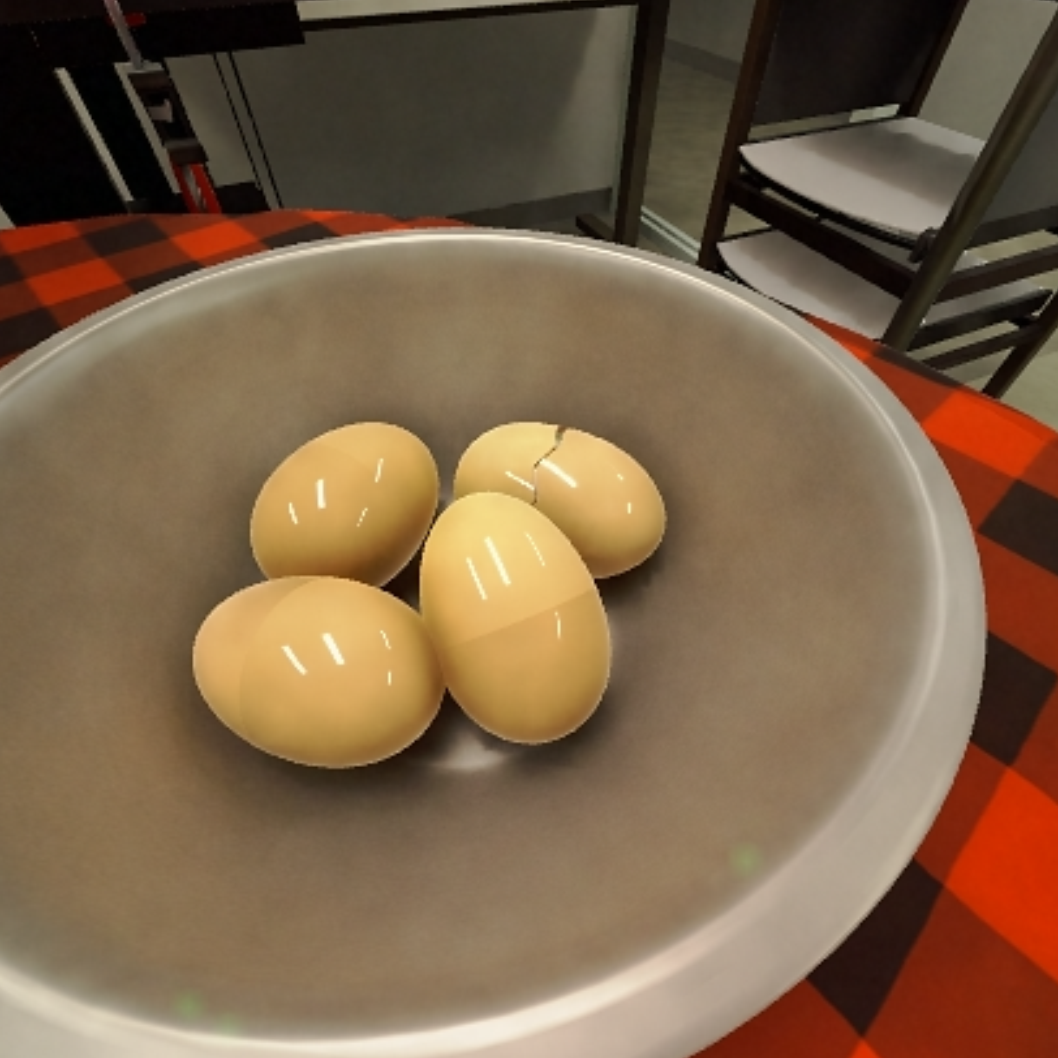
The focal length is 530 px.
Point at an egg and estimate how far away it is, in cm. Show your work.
Pixel: (543, 624)
Endpoints: (472, 495), (557, 739)
Size in pixels = √((557 − 472)² + (739 − 495)²) = 258 px
Physical size ≈ 6.0 cm
Depth = focal length × physical size / size in pixels = 530 × 6.0 / 258 = 12.3 cm
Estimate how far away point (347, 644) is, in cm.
10.9
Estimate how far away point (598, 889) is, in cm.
8.0
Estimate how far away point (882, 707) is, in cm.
7.2
